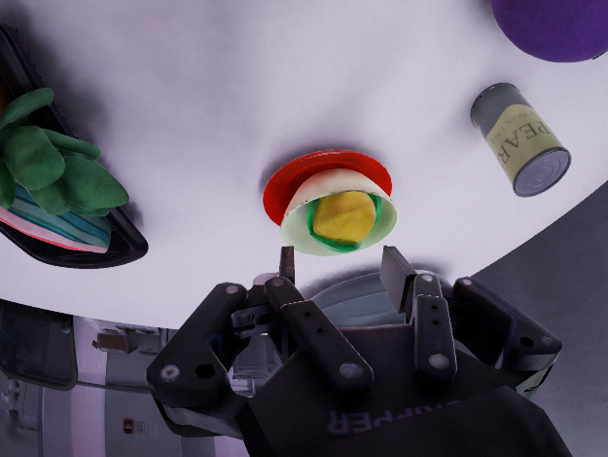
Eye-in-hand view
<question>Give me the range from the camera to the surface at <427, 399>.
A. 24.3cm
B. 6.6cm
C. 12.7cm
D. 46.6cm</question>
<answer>B. 6.6cm</answer>
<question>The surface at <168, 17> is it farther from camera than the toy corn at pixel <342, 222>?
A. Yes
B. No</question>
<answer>B. No</answer>
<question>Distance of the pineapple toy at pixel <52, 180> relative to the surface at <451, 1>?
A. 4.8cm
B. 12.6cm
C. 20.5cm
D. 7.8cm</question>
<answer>C. 20.5cm</answer>
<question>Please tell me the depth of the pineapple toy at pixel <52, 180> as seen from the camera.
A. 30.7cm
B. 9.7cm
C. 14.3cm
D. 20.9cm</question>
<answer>B. 9.7cm</answer>
